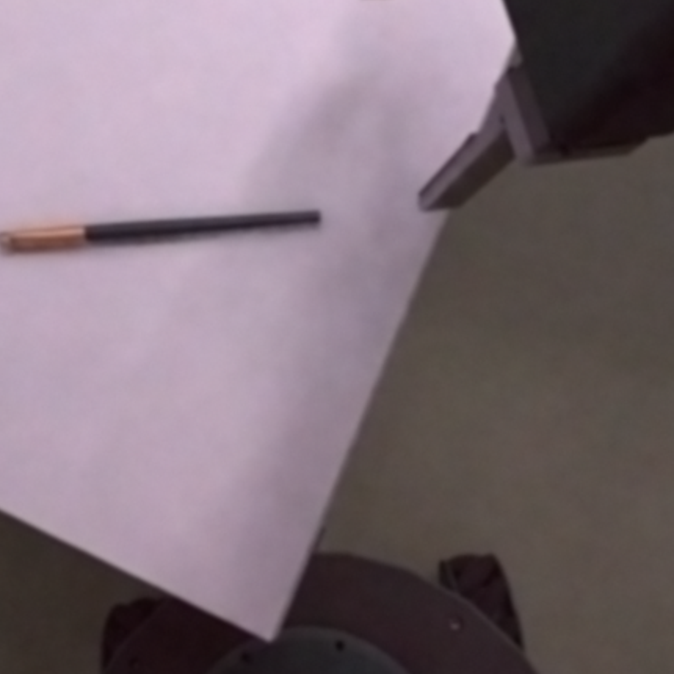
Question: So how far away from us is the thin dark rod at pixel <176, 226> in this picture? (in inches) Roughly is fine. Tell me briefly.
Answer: 10 inches, roughly.

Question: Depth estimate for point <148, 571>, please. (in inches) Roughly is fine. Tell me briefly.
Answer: About 8 inches.

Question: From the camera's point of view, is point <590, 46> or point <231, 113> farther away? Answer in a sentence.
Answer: It's point <231, 113>.

